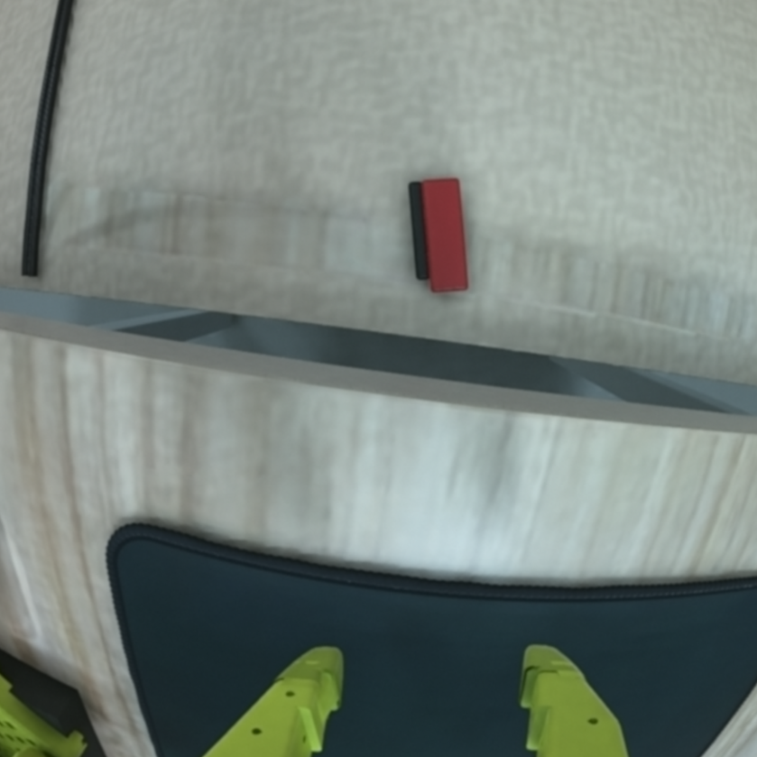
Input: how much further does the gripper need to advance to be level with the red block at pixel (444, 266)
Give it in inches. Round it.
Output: about 3 in
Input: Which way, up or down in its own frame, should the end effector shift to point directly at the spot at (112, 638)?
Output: down
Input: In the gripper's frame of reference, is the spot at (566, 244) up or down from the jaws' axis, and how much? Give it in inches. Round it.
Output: 3 in up
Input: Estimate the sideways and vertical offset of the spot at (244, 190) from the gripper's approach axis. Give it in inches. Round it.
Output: 2 in to the left / 4 in up
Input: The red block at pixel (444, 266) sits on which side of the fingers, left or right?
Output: right
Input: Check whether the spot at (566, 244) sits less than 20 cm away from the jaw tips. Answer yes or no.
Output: yes
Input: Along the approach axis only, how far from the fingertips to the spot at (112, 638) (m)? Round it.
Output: about 0.03 m
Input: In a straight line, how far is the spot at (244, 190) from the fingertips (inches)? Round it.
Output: about 5 in
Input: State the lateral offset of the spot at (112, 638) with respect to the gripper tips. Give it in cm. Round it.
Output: 10 cm to the left
